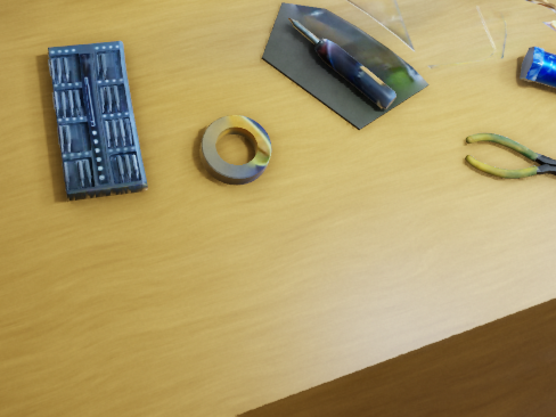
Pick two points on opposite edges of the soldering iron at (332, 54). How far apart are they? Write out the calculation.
Physical span ≈ 13.3 cm
Opposite edges: (288, 18), (391, 103)
Span in pixels = √((391 - 288)² + (103 - 18)²) = 134 px
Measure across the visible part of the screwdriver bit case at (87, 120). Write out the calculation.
Physical span ≈ 6.7 cm
Opposite edges: (57, 125), (133, 114)
Span in pixels = √((133 - 57)² + (125 - 114)²) = 77 px
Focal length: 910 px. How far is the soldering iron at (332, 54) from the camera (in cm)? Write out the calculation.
Distance = focal length × physical span / span in pixels = 910 × 13.3 / 134 = 90.3 cm
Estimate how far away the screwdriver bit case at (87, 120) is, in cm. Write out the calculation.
Distance = focal length × physical span / span in pixels = 910 × 6.7 / 77 = 79.2 cm
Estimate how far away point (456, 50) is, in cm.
93.3
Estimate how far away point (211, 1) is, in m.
0.917
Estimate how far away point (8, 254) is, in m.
0.759
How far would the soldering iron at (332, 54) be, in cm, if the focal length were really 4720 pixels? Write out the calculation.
Distance = focal length × physical span / span in pixels = 4720 × 13.3 / 134 = 468.5 cm
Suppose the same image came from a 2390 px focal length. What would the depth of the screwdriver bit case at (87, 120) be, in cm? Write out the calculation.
Distance = focal length × physical span / span in pixels = 2390 × 6.7 / 77 = 208.0 cm
